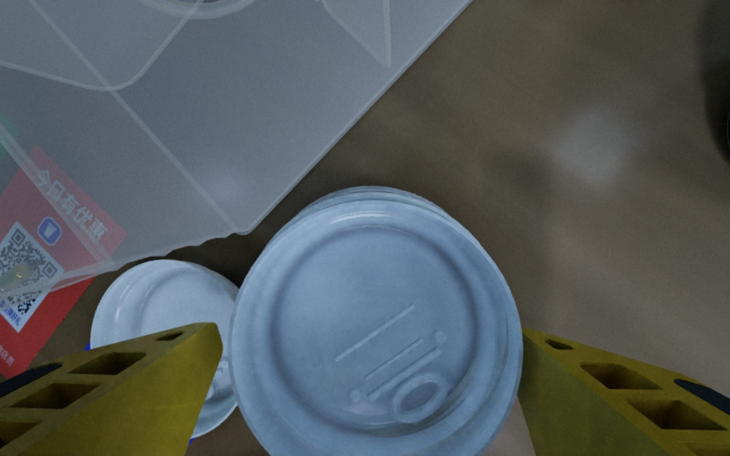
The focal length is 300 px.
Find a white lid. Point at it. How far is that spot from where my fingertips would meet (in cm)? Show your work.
Where the fingertips would meet: pixel (360, 337), depth ≈ 9.6 cm
White lid: pixel (314, 341), depth ≈ 9.9 cm
Forward = object depth − fingertip depth = 9.9 − 9.6 = 0.3 cm
Right of the fingertips ≈ -1.5 cm
Down from the fingertips ≈ 0.3 cm
Straight-line distance = √(forward² + right² + down²) = √(0.3² + (-1.5)² + 0.3²) = 1.6 cm
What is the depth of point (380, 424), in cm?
9.9
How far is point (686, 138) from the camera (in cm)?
11.9
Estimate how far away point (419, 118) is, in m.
0.135
